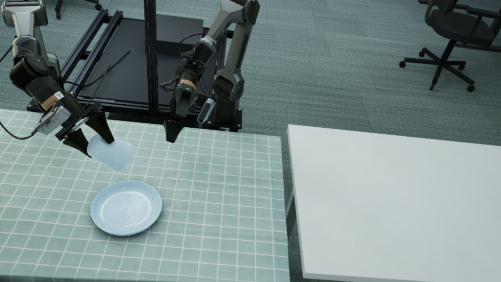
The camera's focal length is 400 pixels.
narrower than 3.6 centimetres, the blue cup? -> no
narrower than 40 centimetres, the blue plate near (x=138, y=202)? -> yes
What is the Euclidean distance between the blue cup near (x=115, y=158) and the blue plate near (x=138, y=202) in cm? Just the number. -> 21.5
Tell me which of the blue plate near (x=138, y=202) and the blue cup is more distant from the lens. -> blue plate
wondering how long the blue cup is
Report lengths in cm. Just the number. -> 10.1
